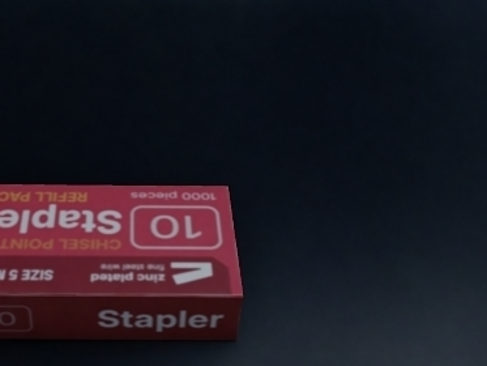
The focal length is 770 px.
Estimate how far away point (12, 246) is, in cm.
13.9
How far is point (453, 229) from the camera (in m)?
0.16
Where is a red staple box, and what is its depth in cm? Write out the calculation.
Pixel: (119, 237)
Edges: (94, 185), (94, 339)
Size in the image = 339 − 185 = 154 px
Real size ≈ 2.9 cm
Depth = focal length × real size ÷ size in the image = 770 × 2.9 ÷ 154 = 14.5 cm
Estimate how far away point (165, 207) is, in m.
0.15
